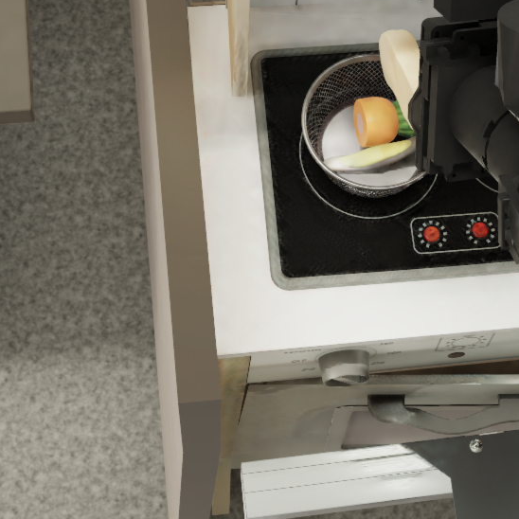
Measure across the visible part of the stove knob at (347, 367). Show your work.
Real size: about 3.7 cm
Opposite edges: (321, 371), (369, 365)
Apparent size = sqrt((369 - 321)^2 + (371 - 365)^2) = 48 px
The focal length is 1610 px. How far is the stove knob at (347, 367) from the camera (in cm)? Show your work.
Distance from the camera = focal length * real size / apparent size = 1610 * 3.7 / 48 = 124.1 cm
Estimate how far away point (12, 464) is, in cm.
178.1
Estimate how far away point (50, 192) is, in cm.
189.2
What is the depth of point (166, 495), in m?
1.792
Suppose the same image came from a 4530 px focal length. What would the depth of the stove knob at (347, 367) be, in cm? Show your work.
Distance from the camera = focal length * real size / apparent size = 4530 * 3.7 / 48 = 349.2 cm
